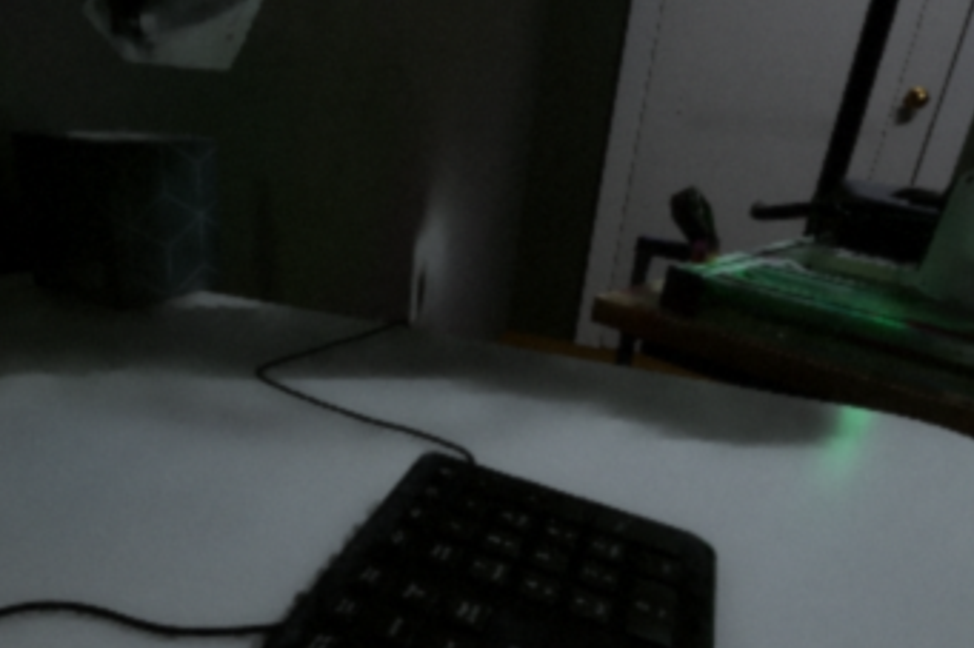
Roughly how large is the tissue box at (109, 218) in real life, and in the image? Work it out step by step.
Actual span ≈ 16.0 cm
Edge pixels: (26, 222), (219, 213)
Apparent span = √((219 − 26)² + (222 − 213)²) = 193 px
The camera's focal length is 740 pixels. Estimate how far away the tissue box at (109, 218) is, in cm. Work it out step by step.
Depth = focal length × actual span ÷ apparent span = 740 × 16.0 ÷ 193 = 61.3 cm
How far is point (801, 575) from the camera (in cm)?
32.4
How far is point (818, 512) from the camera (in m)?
0.373
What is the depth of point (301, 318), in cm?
61.3
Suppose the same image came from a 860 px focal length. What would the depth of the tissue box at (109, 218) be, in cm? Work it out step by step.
Depth = focal length × actual span ÷ apparent span = 860 × 16.0 ÷ 193 = 71.3 cm
